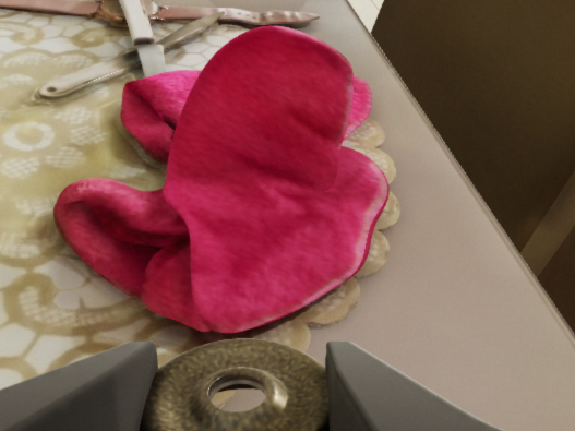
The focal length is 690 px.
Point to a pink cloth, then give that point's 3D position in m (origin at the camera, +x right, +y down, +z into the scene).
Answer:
(290, 181), at (0.001, -0.014, 0.280)

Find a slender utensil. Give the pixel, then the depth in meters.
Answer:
(73, 78), 0.384 meters

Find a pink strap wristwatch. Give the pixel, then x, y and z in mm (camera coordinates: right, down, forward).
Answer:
(44, 4), at (-163, -141, 457)

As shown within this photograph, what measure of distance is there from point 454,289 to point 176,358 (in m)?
0.235

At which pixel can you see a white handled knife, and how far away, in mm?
(138,32), 419 mm

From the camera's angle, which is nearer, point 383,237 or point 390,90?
point 383,237

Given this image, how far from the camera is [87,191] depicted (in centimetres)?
28.4

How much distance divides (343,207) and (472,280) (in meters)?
0.065

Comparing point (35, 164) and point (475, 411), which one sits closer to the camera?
point (475, 411)

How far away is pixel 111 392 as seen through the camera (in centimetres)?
5.6

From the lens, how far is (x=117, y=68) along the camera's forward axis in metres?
0.398

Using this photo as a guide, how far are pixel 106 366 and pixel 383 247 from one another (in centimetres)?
25.7

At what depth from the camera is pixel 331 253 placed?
0.276 metres

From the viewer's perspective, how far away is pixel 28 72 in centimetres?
39.2

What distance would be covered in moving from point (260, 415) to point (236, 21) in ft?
1.420

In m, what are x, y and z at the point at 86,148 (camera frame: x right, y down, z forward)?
(-0.099, -0.033, 0.341)

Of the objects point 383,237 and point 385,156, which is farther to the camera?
point 385,156

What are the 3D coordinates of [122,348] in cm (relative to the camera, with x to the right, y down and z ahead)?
(-1.6, 1.3, 6.7)

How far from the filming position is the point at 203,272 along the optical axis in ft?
0.803

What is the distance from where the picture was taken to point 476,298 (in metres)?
0.292

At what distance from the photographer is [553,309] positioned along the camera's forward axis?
0.957ft
